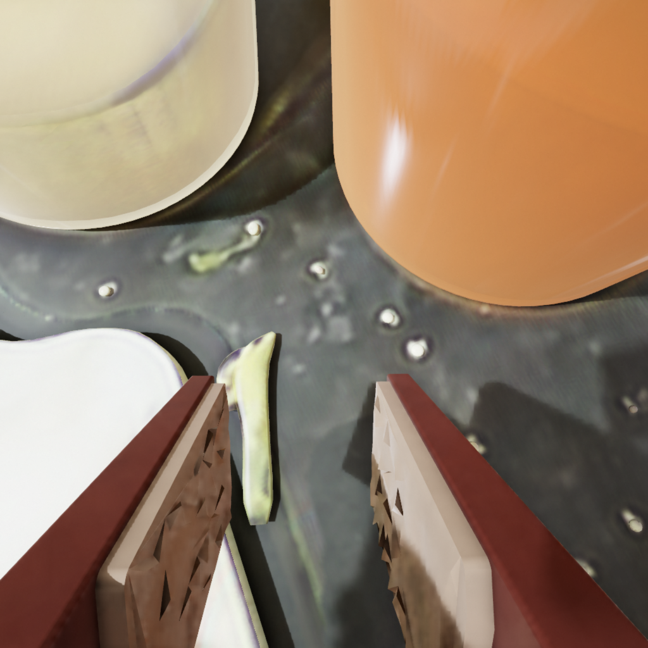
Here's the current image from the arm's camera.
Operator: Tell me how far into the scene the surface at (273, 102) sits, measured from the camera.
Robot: Approx. 144 mm.
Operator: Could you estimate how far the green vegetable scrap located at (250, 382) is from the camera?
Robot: Approx. 111 mm.
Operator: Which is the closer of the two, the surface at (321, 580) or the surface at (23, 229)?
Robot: The surface at (321, 580).
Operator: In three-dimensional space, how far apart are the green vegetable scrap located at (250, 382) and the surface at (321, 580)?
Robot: Approx. 51 mm.
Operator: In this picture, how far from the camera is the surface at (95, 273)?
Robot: Approx. 123 mm.
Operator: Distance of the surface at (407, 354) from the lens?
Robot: Approx. 120 mm.
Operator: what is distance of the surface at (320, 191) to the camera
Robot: Approx. 134 mm.
